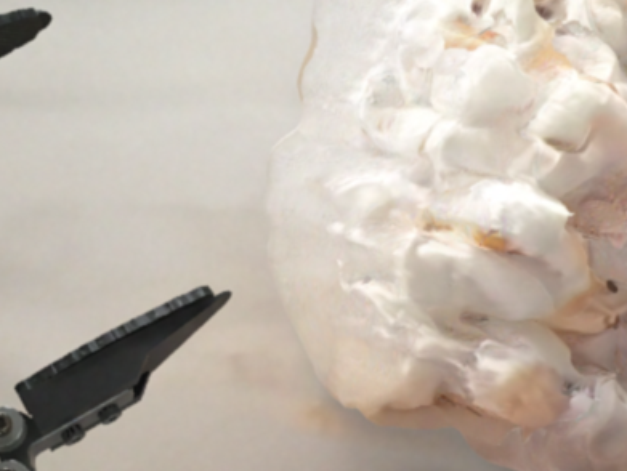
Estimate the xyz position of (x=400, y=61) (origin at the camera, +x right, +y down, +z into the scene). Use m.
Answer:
(0.043, -0.087, 0.492)

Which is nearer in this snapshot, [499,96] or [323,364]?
[499,96]

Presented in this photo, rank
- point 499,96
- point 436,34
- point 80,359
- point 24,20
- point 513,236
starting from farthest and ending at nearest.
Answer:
1. point 436,34
2. point 499,96
3. point 513,236
4. point 24,20
5. point 80,359

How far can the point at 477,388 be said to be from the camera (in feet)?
1.398

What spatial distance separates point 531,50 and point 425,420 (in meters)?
0.182

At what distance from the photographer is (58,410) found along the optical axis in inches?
9.63

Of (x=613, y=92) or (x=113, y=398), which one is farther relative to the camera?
(x=613, y=92)

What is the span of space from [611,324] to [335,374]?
0.131 m

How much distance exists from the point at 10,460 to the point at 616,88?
0.318 metres

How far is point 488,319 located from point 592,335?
0.047 m

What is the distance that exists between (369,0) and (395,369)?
0.664ft

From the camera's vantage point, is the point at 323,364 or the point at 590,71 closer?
the point at 590,71

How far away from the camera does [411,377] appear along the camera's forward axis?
0.435m

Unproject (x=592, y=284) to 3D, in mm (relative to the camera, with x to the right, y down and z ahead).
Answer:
(122, 21, 428)

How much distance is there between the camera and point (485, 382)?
42.4cm

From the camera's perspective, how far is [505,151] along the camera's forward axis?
17.18 inches

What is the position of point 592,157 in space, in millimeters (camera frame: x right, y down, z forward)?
(121, -34, 424)

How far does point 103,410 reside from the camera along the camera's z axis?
0.831 feet

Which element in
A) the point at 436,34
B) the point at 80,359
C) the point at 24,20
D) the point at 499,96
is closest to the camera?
the point at 80,359

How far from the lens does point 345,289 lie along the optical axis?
46.2cm

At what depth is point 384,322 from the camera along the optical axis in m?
0.443

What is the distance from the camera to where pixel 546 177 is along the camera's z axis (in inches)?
16.69

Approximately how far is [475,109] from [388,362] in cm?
12.2
